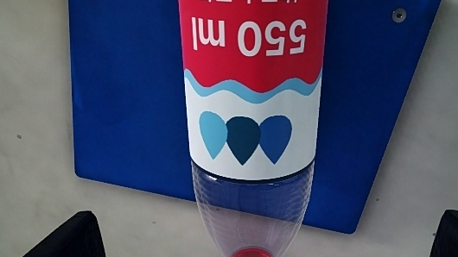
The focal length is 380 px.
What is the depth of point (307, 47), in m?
0.146
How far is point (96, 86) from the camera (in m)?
0.221
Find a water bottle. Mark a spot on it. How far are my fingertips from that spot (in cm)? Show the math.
Where the fingertips would meet: at (267, 237), depth ≈ 11.6 cm
Water bottle: at (244, 213), depth ≈ 17.1 cm
Ahead = object depth - fingertip depth = 17.1 - 11.6 = 5.5 cm
Right of the fingertips ≈ -0.8 cm
Down from the fingertips ≈ 0.5 cm
Distance = √(ahead² + right² + down²) = √(5.5² + (-0.8)² + 0.5²) = 5.6 cm
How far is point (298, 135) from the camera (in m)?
0.161
